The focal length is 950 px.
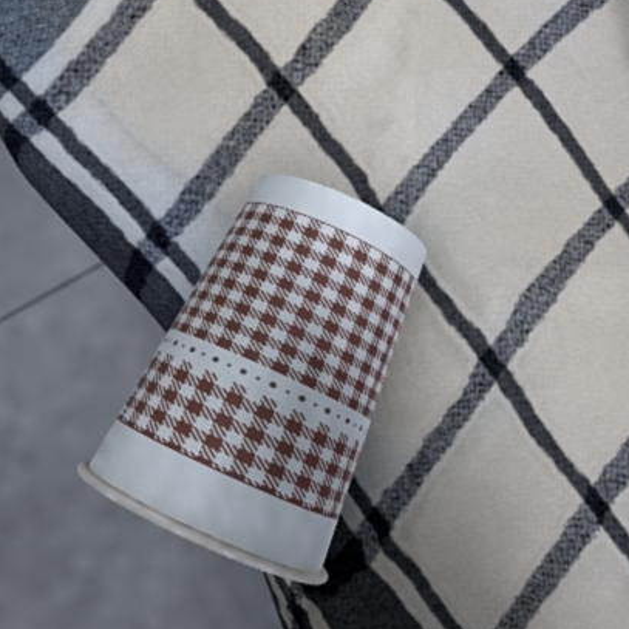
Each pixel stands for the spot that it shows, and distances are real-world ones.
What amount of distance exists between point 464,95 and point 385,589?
153mm

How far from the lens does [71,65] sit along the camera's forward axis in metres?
0.295

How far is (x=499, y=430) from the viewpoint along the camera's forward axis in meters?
0.289

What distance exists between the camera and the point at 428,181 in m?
0.293

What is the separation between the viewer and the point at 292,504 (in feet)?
0.757

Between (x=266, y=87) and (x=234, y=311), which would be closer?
(x=234, y=311)

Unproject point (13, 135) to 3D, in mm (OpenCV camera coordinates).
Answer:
(-97, -57, 303)

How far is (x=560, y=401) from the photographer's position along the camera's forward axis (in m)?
0.289

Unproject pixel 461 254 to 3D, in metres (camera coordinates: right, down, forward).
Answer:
(0.045, -0.018, 0.291)

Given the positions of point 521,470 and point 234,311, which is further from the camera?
point 521,470

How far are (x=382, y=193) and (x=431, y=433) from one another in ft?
0.246

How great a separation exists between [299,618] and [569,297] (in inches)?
5.13

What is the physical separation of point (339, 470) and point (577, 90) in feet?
0.469

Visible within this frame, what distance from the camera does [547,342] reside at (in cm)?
29.0

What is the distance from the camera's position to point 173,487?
224mm

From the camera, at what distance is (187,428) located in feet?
0.750

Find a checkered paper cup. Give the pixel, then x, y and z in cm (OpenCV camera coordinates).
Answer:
[265,342], at (-1.2, 0.7, 23.3)
